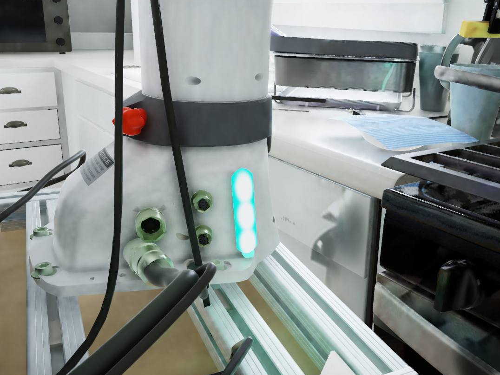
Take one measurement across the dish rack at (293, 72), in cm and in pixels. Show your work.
True size ≈ 30.0 cm
Edge pixels: (274, 73), (414, 75)
Size in the image = √((414 − 274)² + (75 − 73)²) = 140 px
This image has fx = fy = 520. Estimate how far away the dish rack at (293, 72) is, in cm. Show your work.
Depth = focal length × true size / size in the image = 520 × 30.0 / 140 = 111.4 cm
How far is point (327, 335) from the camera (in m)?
0.40
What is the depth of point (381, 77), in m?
1.10
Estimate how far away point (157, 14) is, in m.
0.36
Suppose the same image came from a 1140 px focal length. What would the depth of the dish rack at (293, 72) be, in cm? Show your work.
Depth = focal length × true size / size in the image = 1140 × 30.0 / 140 = 244.3 cm
